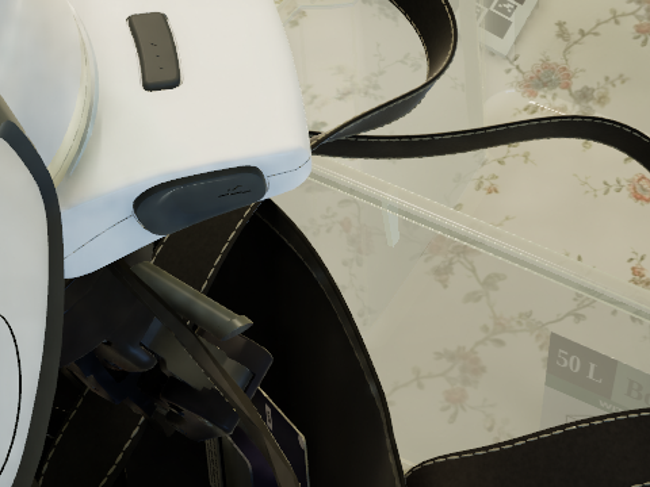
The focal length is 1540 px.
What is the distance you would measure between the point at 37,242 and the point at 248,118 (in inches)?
3.44

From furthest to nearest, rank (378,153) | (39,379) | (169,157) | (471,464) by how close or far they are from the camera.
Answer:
(378,153)
(471,464)
(169,157)
(39,379)

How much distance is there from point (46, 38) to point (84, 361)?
0.152 m

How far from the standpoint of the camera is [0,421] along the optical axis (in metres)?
0.265

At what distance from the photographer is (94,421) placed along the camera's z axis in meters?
0.538

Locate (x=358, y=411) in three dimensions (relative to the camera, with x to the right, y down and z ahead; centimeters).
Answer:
(1.2, 6.1, 55.5)

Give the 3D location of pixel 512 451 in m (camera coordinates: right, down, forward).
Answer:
(0.063, 0.070, 0.514)

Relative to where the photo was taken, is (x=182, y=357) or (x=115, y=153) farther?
(x=182, y=357)

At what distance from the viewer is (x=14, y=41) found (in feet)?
1.005

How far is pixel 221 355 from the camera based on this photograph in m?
0.448

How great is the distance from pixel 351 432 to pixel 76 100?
10.36 inches

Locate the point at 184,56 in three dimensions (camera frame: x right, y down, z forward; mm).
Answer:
(-33, -44, 358)

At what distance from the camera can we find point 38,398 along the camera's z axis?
0.279 m

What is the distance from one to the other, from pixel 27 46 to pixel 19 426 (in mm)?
85

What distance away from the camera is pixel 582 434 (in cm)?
51.3

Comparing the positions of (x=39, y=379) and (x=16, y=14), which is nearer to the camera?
(x=39, y=379)

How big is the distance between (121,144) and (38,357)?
0.080 metres

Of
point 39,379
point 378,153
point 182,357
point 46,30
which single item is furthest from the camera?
point 378,153

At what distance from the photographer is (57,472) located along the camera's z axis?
1.766 feet

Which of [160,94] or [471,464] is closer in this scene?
[160,94]

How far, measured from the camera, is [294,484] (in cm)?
36.1

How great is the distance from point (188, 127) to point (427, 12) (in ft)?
1.099

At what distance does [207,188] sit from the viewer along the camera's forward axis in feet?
1.170
